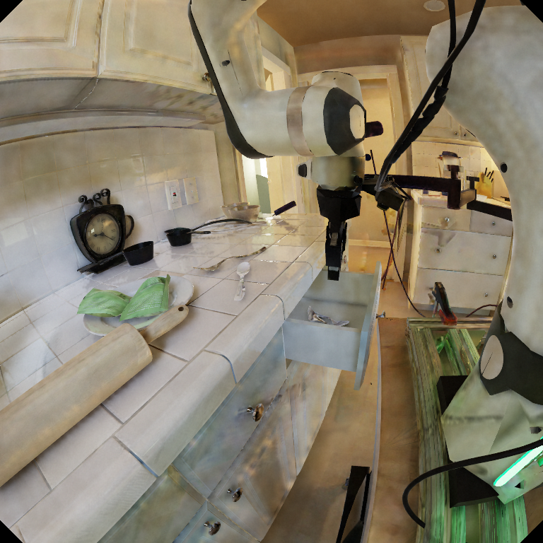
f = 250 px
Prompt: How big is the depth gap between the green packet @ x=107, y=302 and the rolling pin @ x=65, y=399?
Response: 21.2cm

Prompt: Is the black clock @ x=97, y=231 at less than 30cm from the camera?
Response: Nope

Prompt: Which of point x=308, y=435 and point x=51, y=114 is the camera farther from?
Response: Point x=308, y=435

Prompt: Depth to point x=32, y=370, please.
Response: 24.8cm

